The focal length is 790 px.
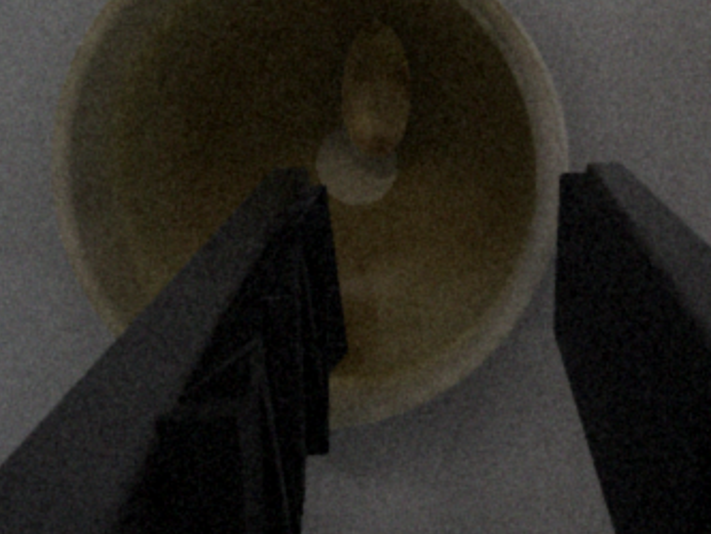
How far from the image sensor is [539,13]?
14.9 centimetres

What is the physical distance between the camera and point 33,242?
17.2 centimetres

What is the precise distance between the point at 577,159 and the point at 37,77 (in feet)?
0.365

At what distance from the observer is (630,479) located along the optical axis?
0.173 ft

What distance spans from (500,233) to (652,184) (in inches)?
1.31

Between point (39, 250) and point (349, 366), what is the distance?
0.074 m

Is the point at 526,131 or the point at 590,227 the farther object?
the point at 526,131

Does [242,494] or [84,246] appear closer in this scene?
[242,494]

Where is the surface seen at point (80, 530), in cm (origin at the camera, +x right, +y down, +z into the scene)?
(-1.1, 1.1, 3.3)

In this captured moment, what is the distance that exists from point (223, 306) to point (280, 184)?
0.028 meters

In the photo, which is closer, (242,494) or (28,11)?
(242,494)

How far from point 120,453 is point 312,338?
31 millimetres

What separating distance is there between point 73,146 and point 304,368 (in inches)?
2.36

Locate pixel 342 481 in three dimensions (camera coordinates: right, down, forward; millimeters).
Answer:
(-2, 46, 171)

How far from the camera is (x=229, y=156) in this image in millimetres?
154

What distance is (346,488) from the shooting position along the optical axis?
171 millimetres

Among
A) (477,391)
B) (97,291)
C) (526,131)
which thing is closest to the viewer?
(97,291)

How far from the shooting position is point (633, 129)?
0.491ft

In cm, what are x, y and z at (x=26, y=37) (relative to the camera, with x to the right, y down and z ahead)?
(-6.7, -4.7, 16.5)

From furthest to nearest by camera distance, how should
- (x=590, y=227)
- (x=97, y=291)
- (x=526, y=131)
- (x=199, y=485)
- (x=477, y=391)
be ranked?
1. (x=477, y=391)
2. (x=526, y=131)
3. (x=97, y=291)
4. (x=590, y=227)
5. (x=199, y=485)

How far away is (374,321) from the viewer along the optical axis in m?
0.152

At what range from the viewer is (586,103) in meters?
0.150

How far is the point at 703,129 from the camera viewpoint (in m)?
0.148
